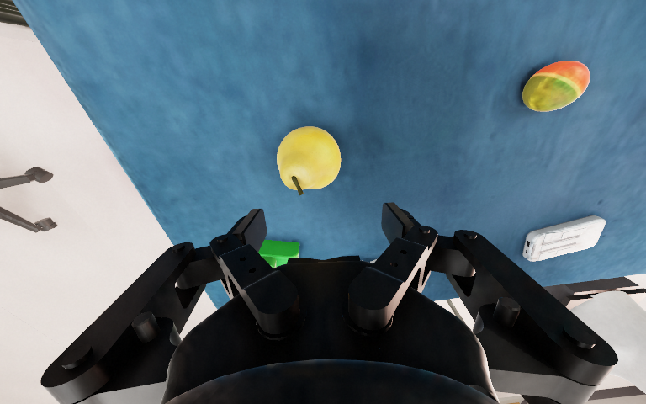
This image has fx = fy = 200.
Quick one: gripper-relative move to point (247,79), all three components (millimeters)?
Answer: Measured from the fingertips in the gripper frame, point (247,79) lies 83mm to the left, 109mm up and 121mm forward.
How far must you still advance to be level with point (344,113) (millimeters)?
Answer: Depth-wise, along the approach, point (344,113) lies in front of the fingers by 129mm.
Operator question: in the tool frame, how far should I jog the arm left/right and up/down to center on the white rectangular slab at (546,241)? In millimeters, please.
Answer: The sideways and vertical offset from the gripper's axis to the white rectangular slab at (546,241) is 379mm to the right and 122mm down.
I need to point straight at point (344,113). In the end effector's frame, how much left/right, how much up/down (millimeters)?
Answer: The in-plane displacement from the gripper axis to point (344,113) amounts to 27mm to the right and 75mm up.
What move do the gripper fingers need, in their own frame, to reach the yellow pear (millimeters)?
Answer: Seen from the gripper's frame, the fingertips reach the yellow pear by moving 15mm to the left, 22mm up and 49mm forward.
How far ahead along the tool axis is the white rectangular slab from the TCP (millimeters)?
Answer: Ignoring sideways offset, the white rectangular slab is ahead of the fingertips along the approach axis by 149mm.
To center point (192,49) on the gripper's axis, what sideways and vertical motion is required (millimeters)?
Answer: To center point (192,49) on the tool axis, the gripper moves 135mm to the left and 135mm up.
